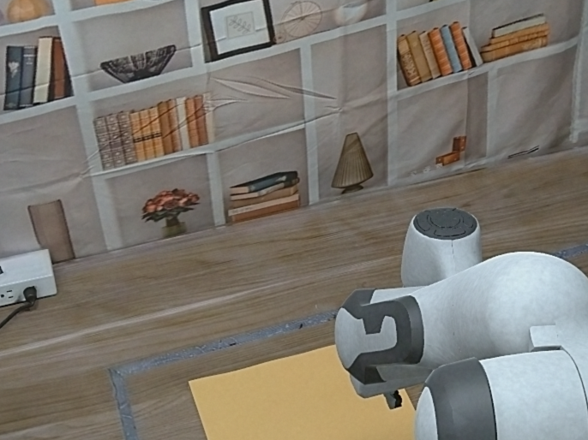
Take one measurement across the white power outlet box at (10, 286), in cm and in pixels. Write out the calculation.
Physical size ≈ 8.1 cm
Endpoints: (4, 257), (14, 304)
Size in pixels = √((14 - 4)² + (304 - 257)²) = 48 px
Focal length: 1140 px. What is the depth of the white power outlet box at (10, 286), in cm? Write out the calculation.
Distance from the camera = focal length × physical size / size in pixels = 1140 × 8.1 / 48 = 192.4 cm
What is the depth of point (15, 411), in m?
1.689
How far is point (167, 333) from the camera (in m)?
1.806
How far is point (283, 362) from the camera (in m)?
1.751
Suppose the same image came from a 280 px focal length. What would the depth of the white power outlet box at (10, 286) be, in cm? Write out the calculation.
Distance from the camera = focal length × physical size / size in pixels = 280 × 8.1 / 48 = 47.2 cm
